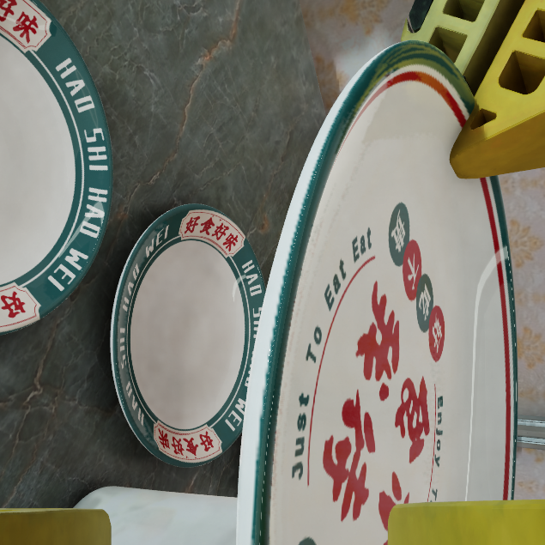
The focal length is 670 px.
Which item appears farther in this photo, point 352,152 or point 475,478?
point 475,478

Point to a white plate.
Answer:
(209, 332)

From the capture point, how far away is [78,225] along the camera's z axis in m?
0.38

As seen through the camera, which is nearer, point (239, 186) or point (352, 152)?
point (352, 152)

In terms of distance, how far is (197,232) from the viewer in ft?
1.57

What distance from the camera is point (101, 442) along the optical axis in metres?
0.41

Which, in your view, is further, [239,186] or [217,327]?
[239,186]

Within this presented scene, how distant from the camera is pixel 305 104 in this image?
658 mm

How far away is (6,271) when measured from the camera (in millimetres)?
340

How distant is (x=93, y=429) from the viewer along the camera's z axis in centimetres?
40.5

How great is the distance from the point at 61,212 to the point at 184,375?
0.15 meters

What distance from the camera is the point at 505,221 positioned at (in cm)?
22.0

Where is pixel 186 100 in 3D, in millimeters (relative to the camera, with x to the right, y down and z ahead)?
(-63, -126, 493)

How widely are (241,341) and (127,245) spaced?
0.453 feet

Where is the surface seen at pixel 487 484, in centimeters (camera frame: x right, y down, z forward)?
(7.2, 7.1, 22.5)

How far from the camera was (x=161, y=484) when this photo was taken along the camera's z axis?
0.46m

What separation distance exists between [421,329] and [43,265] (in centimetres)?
23.6

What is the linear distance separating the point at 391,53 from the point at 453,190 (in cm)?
8.0
